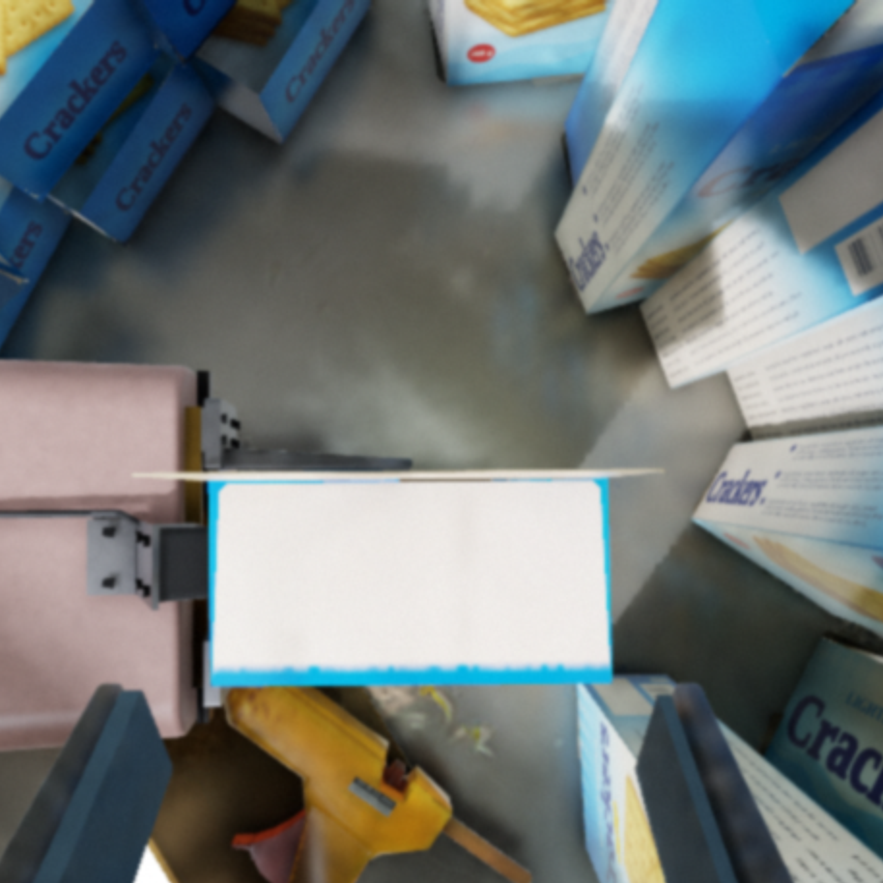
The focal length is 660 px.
How far must I translate sideways so my jaws align with the yellow glue gun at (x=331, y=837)? In centimeters, please. Answer: 5.5 left
sideways move needed to align with the cracker box at (x=167, y=126)? In centimeters, please. Answer: 15.4 left
Left/right offset of pixel (x=254, y=814) with respect to the end effector? In centimeters, please. Answer: 10.8 left
How far ahead of the fingertips is the cracker box at (x=167, y=126), measured along the gripper's pointing direction? In centimeters, please. Number only. Answer: 37.8
how far in front of the tool tip is the yellow glue gun, along the approach
In centimeters, please. Number only. Answer: 13.5
How far must the fingertips go to be at pixel (x=416, y=621)? In centimeters, please. Number only. Answer: 7.4
How far is pixel (x=254, y=814) from where the picture was taken? In centimeters, please. Number only. Answer: 42.0
